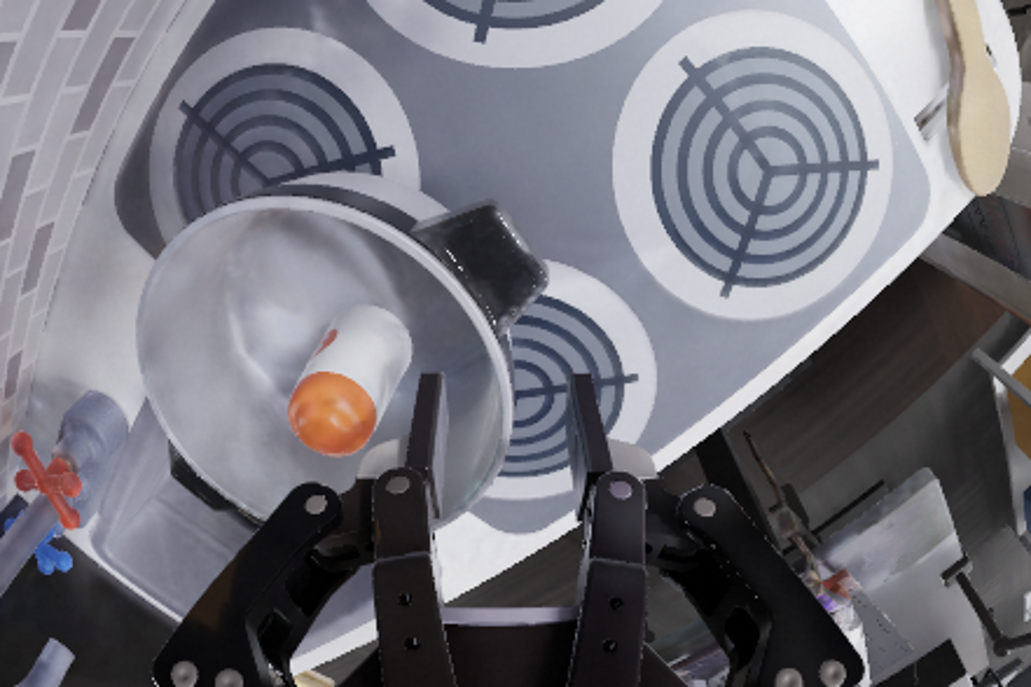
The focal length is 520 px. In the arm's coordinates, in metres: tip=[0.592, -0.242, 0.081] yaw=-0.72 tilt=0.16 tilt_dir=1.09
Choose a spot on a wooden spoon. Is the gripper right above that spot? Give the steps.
Wooden spoon: pixel (980, 146)
Where the gripper would land: (510, 353)
Gap right in the picture: about 0.195 m
Gap up in the picture: about 0.092 m
Picture right, in the arm's axes = (cos(yaw), sin(yaw)) = (cos(-0.72), sin(-0.72)) = (0.752, -0.659)
Picture up, in the arm's axes = (-sin(yaw), cos(yaw)) = (0.659, 0.752)
Move = gap right * picture right + gap up * picture up = 0.195 * (0.752, -0.659) + 0.092 * (0.659, 0.752) = (0.207, -0.059) m
Goal = tip + move = (0.592, -0.242) + (0.207, -0.059) = (0.799, -0.301) m
Distance to move = sqrt(0.207^2 + (-0.059)^2) = 0.215 m
Lined up (within 0.02 m)? 0.215 >= 0.02, so no
